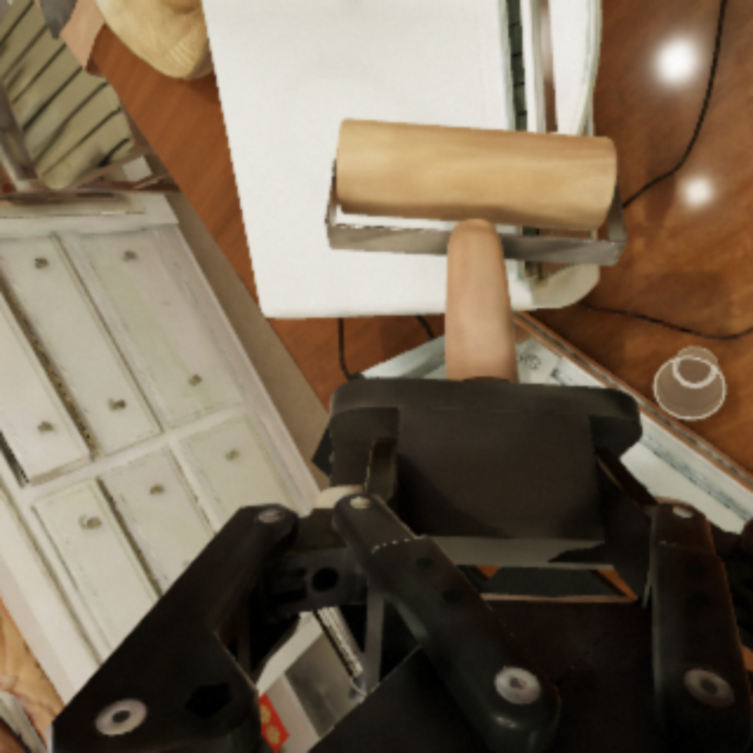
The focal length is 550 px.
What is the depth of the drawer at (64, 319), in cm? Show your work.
Actual span ≈ 64.5 cm
Opposite edges: (20, 238), (133, 446)
Apparent span = √((133 − 20)² + (446 − 238)²) = 237 px
Distance = focal length × actual span / apparent span = 550 × 64.5 / 237 = 149.7 cm
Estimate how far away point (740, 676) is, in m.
0.075
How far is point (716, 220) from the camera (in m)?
0.443
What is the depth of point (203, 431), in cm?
168.9
